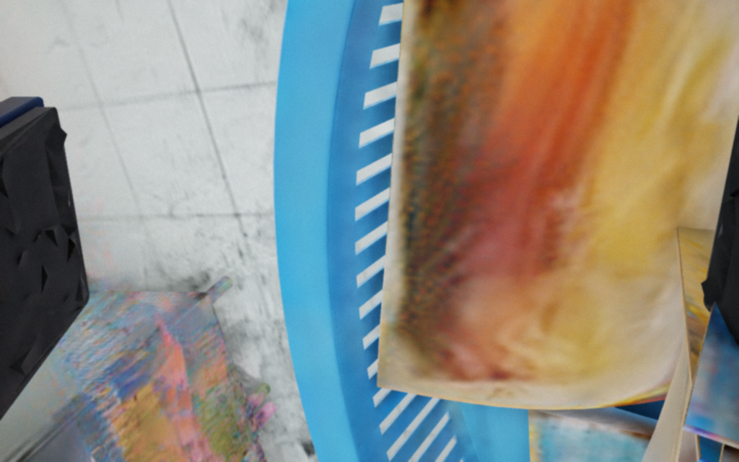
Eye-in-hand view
the spot at pixel (466,48) left/right of gripper - right
end effector advance needed to reach the spot at pixel (388,23) - 4.1 centimeters
gripper lateral delta to the spot at pixel (353,182) - left: 0.7 centimeters
